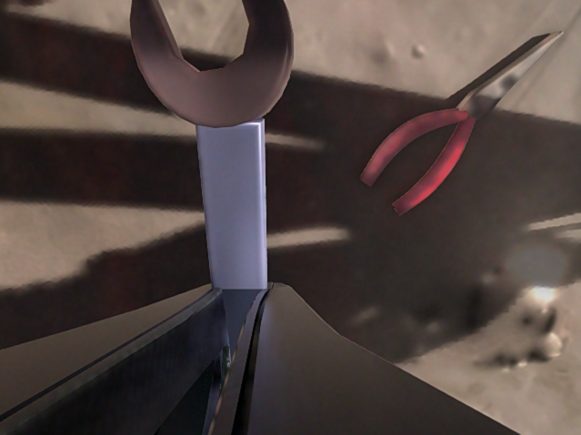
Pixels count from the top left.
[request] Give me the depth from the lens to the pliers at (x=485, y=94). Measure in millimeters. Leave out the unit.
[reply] 263
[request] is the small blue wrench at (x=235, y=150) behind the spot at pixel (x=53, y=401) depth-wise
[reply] yes
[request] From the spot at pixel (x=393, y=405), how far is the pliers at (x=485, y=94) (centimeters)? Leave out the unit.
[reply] 28.9
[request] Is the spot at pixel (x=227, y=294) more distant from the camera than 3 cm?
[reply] yes
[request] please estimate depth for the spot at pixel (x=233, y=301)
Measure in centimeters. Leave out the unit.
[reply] 6.6
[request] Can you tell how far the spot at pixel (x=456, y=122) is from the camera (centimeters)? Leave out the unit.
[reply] 27.0
